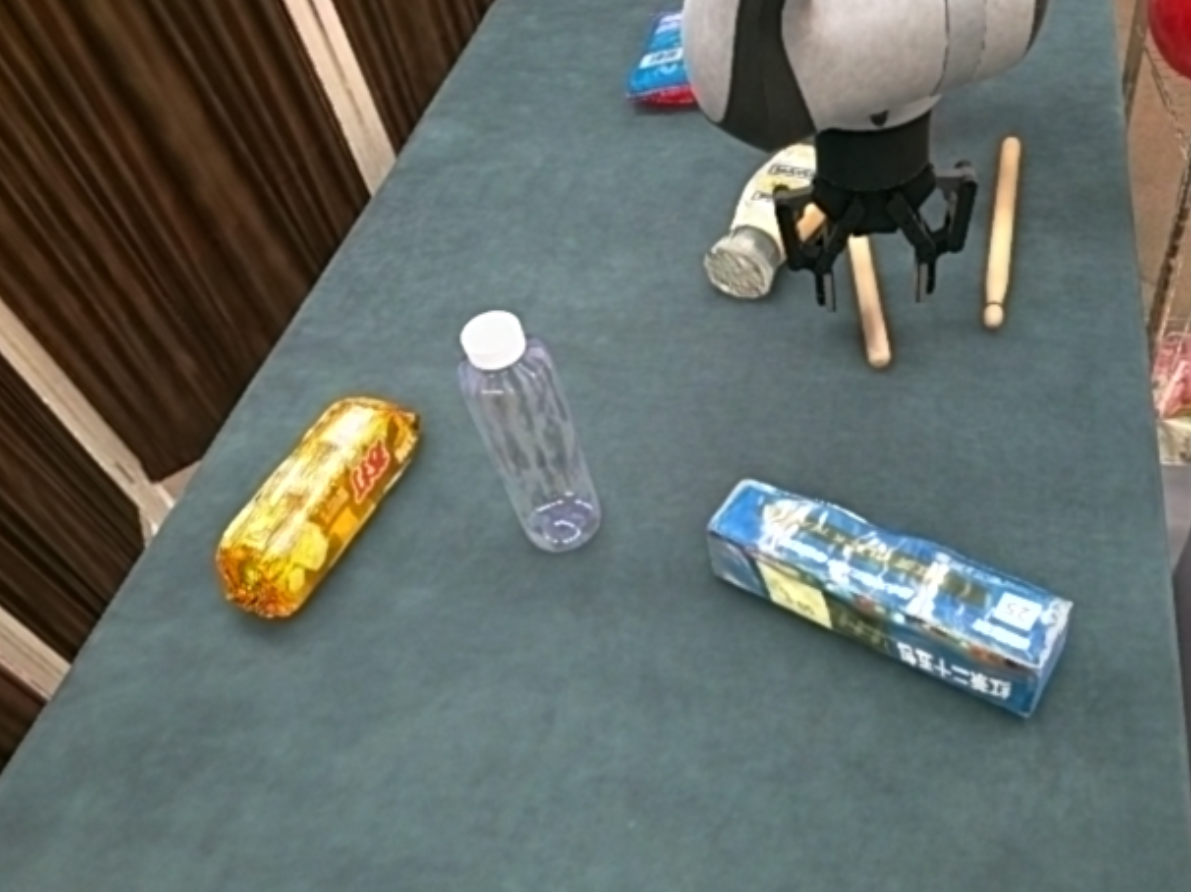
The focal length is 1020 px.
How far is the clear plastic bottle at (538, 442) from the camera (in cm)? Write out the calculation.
Real size ≈ 5.5 cm
Edge pixels: (491, 461), (575, 429)
Size in the image = √((575 − 491)² + (461 − 429)²) = 90 px
Depth = focal length × real size ÷ size in the image = 1020 × 5.5 ÷ 90 = 62.3 cm
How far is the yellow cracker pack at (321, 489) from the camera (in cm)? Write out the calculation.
Real size ≈ 18.3 cm
Edge pixels: (237, 603), (388, 402)
Size in the image = √((388 − 237)² + (603 − 402)²) = 251 px
Depth = focal length × real size ÷ size in the image = 1020 × 18.3 ÷ 251 = 74.4 cm
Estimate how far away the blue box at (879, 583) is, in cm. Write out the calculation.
Real size ≈ 21.1 cm
Edge pixels: (717, 510), (1054, 662)
Size in the image = √((1054 − 717)² + (662 − 510)²) = 370 px
Depth = focal length × real size ÷ size in the image = 1020 × 21.1 ÷ 370 = 58.2 cm
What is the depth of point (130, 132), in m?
1.19
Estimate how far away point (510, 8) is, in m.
1.24
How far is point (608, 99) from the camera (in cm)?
106.7
